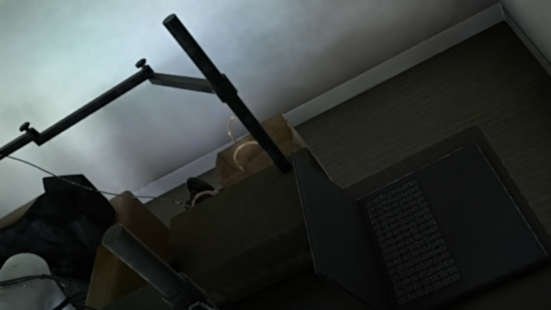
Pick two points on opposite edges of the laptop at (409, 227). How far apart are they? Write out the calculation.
True span ≈ 43.3 cm
Edges: (307, 232), (527, 222)
Span in pixels = √((527 − 307)² + (232 − 222)²) = 220 px
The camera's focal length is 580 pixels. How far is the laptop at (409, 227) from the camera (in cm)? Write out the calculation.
Depth = focal length × true span ÷ span in pixels = 580 × 43.3 ÷ 220 = 114.2 cm
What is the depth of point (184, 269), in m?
1.38
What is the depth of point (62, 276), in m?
2.10
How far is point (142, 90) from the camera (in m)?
2.89
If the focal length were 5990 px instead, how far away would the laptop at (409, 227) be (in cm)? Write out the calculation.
Depth = focal length × true span ÷ span in pixels = 5990 × 43.3 ÷ 220 = 1178.9 cm
